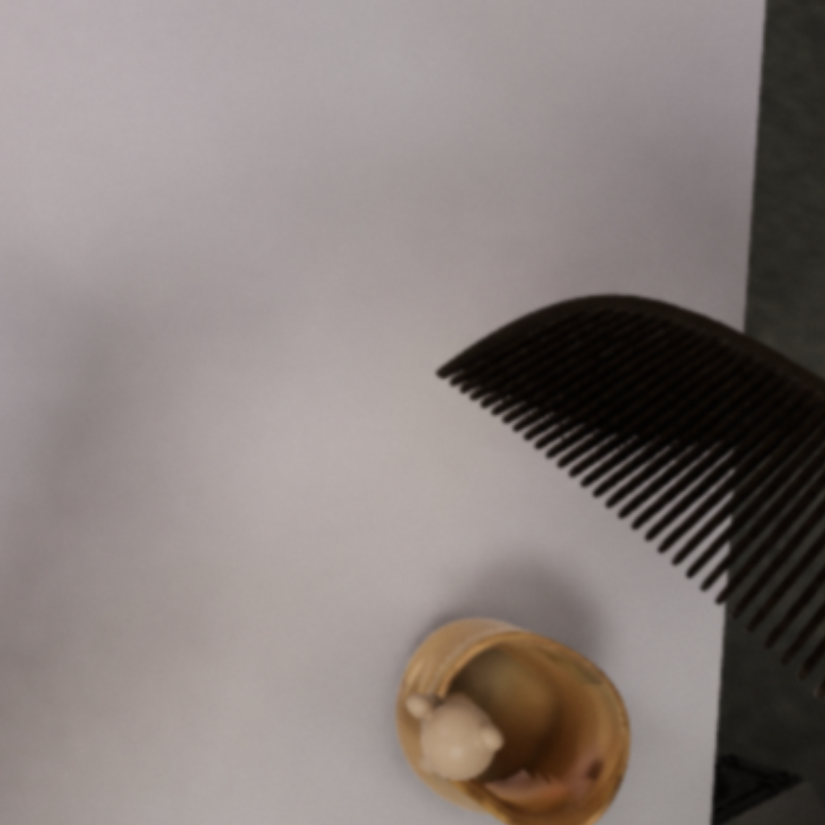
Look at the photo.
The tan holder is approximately 0.097m in width.
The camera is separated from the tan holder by 0.287m.
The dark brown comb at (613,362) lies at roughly 0.119m from the camera.
